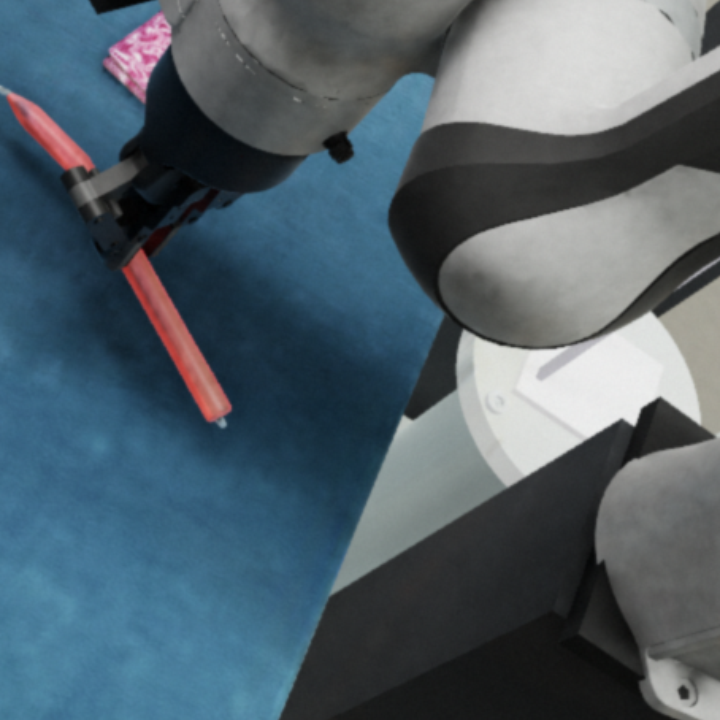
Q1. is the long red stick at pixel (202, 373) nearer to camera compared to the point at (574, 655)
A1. yes

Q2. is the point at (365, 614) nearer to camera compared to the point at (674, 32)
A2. no

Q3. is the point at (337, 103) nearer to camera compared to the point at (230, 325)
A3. yes

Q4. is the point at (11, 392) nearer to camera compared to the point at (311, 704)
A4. yes

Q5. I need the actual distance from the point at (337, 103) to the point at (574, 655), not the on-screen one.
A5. ~421 millimetres

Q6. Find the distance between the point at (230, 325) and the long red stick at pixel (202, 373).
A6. ~73 millimetres

